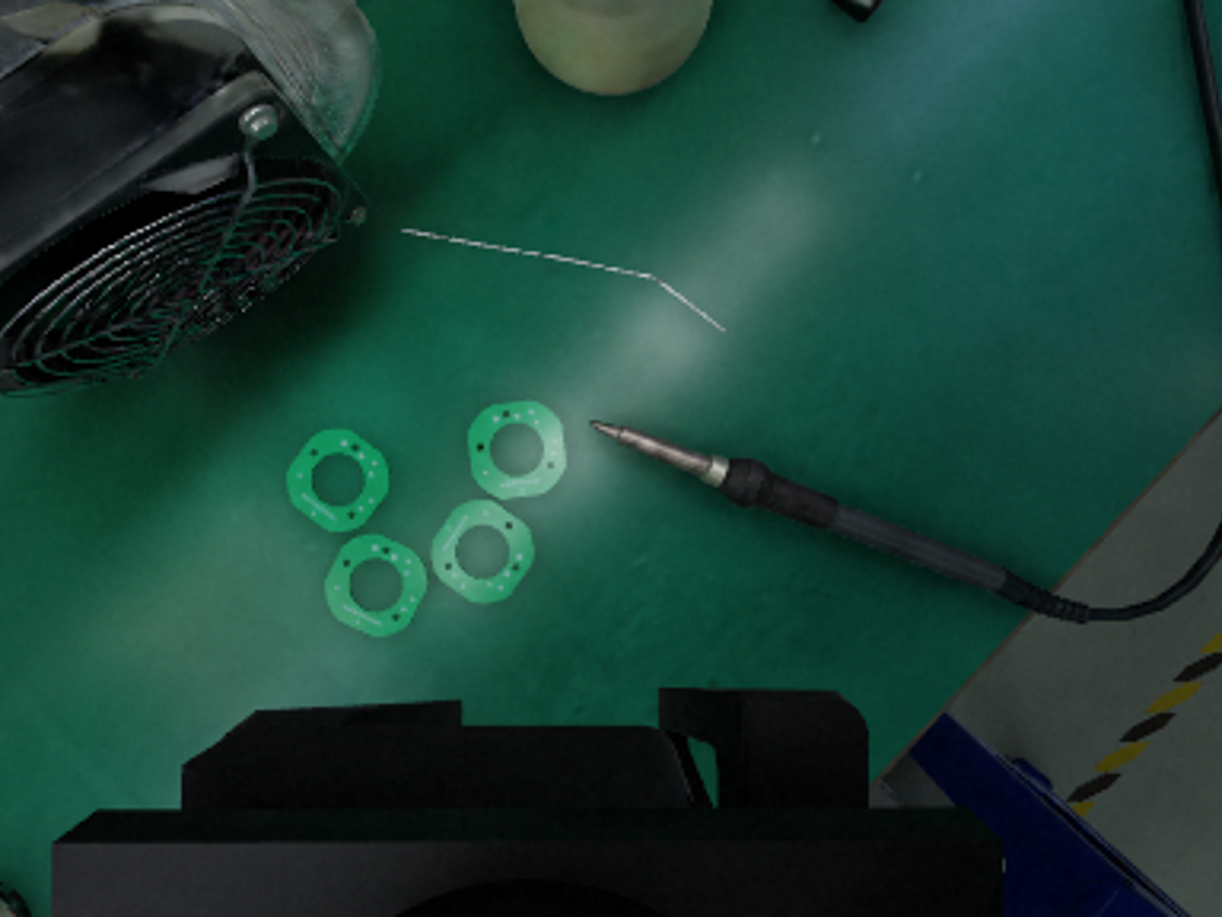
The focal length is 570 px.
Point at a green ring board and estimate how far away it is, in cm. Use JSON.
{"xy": [297, 485], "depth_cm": 24.6}
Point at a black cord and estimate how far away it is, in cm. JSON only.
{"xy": [1179, 590], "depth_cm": 24.0}
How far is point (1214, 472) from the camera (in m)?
1.00
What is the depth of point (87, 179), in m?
0.12
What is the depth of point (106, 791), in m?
0.25
